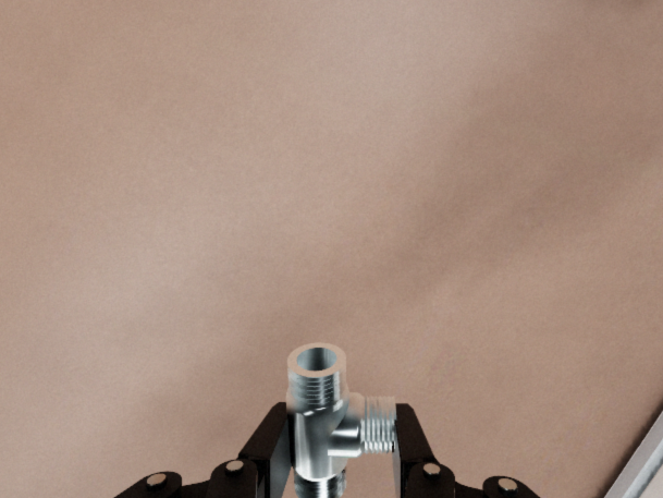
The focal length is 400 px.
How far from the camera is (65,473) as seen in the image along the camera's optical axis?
29.8cm

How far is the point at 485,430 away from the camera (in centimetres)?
26.8

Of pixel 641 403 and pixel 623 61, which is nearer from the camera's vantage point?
pixel 623 61

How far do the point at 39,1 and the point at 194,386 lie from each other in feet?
0.756

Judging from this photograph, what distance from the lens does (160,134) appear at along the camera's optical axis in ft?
0.734

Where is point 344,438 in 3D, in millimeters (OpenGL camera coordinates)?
(5, -65, -137)

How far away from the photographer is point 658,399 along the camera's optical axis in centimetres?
25.3

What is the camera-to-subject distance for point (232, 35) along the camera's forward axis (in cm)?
20.6

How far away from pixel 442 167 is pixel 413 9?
82 mm

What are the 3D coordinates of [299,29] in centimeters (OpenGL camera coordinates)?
(-1.6, 11.3, -20.3)

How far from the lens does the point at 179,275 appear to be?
0.248m

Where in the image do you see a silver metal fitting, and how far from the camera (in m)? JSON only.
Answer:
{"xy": [323, 423], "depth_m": 0.135}

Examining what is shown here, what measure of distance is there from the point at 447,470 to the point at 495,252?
0.496 ft

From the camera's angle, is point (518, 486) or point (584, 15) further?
point (584, 15)

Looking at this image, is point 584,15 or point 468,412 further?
point 468,412

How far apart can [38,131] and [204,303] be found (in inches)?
5.10

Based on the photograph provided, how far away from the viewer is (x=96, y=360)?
0.881 ft

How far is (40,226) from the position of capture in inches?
9.60
